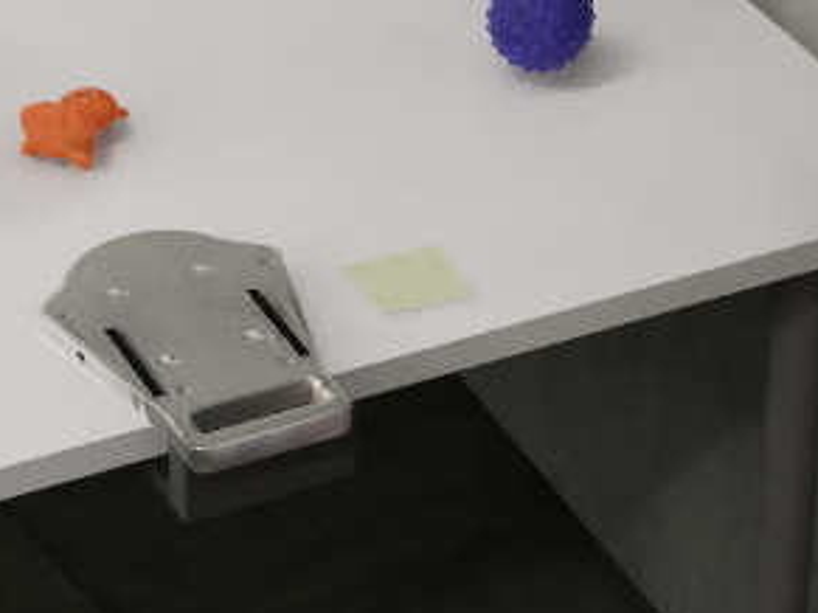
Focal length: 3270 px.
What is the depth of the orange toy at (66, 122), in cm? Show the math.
Physical span ≈ 6.9 cm
Endpoints: (20, 111), (103, 132)
Span in pixels = √((103 - 20)² + (132 - 111)²) = 86 px
Depth = focal length · physical span / span in pixels = 3270 · 6.9 / 86 = 262.4 cm
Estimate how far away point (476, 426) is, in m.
3.54
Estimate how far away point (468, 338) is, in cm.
236.7
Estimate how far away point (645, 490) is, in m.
3.22
